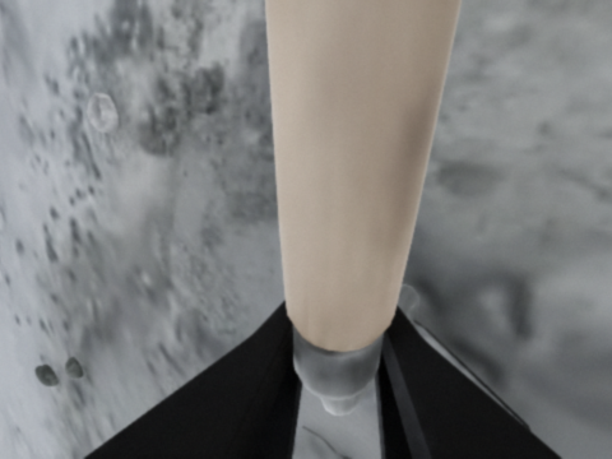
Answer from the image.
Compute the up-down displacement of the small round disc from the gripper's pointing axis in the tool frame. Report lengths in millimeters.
up 28 millimeters
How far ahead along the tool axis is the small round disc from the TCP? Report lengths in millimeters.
149 millimeters
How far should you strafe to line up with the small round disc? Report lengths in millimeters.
left 154 millimeters
